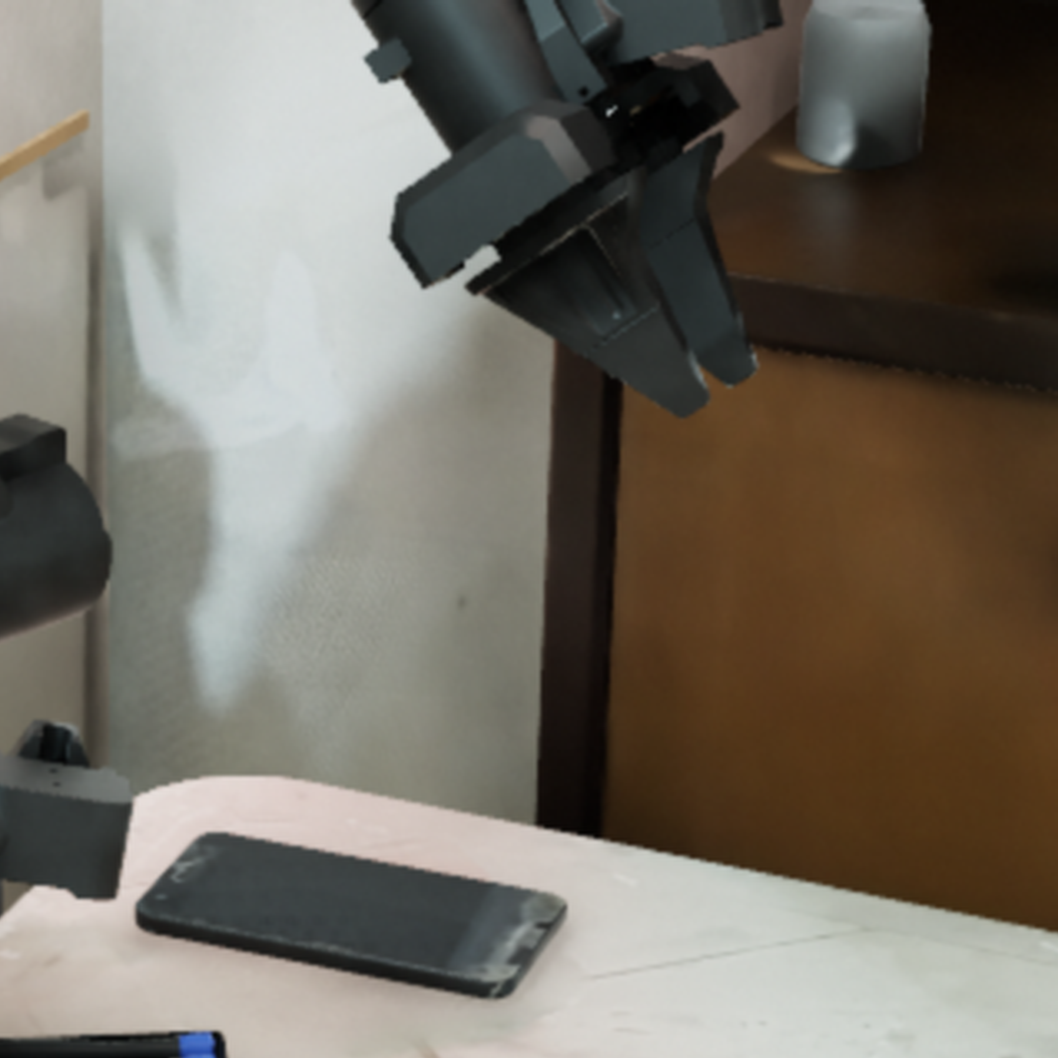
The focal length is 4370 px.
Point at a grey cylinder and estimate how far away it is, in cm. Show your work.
Location: (887, 107)
Edge pixels: (799, 81), (924, 89)
Apparent span = √((924 - 799)² + (89 - 81)²) = 125 px
Real span ≈ 4.7 cm
Depth = focal length × real span / apparent span = 4370 × 4.7 / 125 = 164.3 cm
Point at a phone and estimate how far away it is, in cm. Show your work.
Location: (469, 953)
Edge pixels: (159, 878), (543, 950)
Apparent span = √((543 - 159)² + (950 - 878)²) = 391 px
Real span ≈ 14.2 cm
Depth = focal length × real span / apparent span = 4370 × 14.2 / 391 = 158.7 cm
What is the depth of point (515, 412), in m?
2.096
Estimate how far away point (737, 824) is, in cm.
167.2
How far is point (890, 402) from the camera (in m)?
1.573
